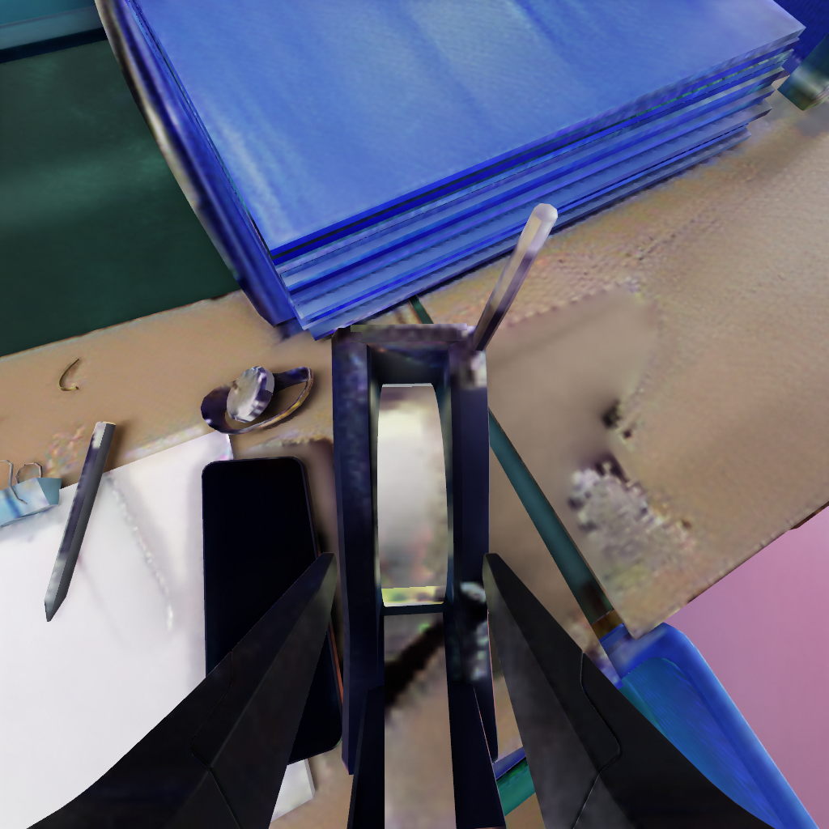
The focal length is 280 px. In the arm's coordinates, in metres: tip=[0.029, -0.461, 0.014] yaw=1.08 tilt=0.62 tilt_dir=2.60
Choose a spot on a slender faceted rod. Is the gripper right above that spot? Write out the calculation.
Slender faceted rod: at (484, 333)
Where the gripper would land: (409, 558)
Gap right in the image: about 0.029 m
Gap up in the image: about 0.084 m
Image right, in the arm's axes = (cos(yaw), sin(yaw)) = (cos(1.08), sin(1.08)) = (0.471, 0.882)
Image up, in the arm's axes = (-sin(yaw), cos(yaw)) = (-0.882, 0.471)
Move = gap right * image right + gap up * image up = 0.029 * (0.471, 0.882) + 0.084 * (-0.882, 0.471) = (-0.060, 0.065) m
New position = tip + move = (0.029, -0.461) + (-0.060, 0.065) = (-0.031, -0.396) m
Distance to move = sqrt((-0.060)^2 + 0.065^2) = 0.088 m
Lined up (within 0.02 m)? 0.088 >= 0.02, so no
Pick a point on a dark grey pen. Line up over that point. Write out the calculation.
Dark grey pen: at (78, 512)
Where the gripper would land: (409, 558)
Gap right in the image: about -0.209 m
Gap up in the image: about 0.010 m
Image right, in the arm's axes = (cos(yaw), sin(yaw)) = (cos(1.08), sin(1.08)) = (0.471, 0.882)
Image up, in the arm's axes = (-sin(yaw), cos(yaw)) = (-0.882, 0.471)
Move = gap right * image right + gap up * image up = -0.209 * (0.471, 0.882) + 0.010 * (-0.882, 0.471) = (-0.107, -0.180) m
New position = tip + move = (0.029, -0.461) + (-0.107, -0.180) = (-0.078, -0.641) m
Distance to move = sqrt((-0.107)^2 + (-0.180)^2) = 0.209 m
Lined up to begin with (within 0.02 m)? 0.209 >= 0.02, so no
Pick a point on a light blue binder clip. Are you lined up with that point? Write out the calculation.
Light blue binder clip: at (23, 507)
Where the gripper would land: (409, 558)
Gap right in the image: about -0.244 m
Gap up in the image: about 0.013 m
Image right, in the arm's axes = (cos(yaw), sin(yaw)) = (cos(1.08), sin(1.08)) = (0.471, 0.882)
Image up, in the arm's axes = (-sin(yaw), cos(yaw)) = (-0.882, 0.471)
Move = gap right * image right + gap up * image up = -0.244 * (0.471, 0.882) + 0.013 * (-0.882, 0.471) = (-0.126, -0.209) m
New position = tip + move = (0.029, -0.461) + (-0.126, -0.209) = (-0.097, -0.670) m
Distance to move = sqrt((-0.126)^2 + (-0.209)^2) = 0.244 m
Lined up (within 0.02 m)? 0.244 >= 0.02, so no
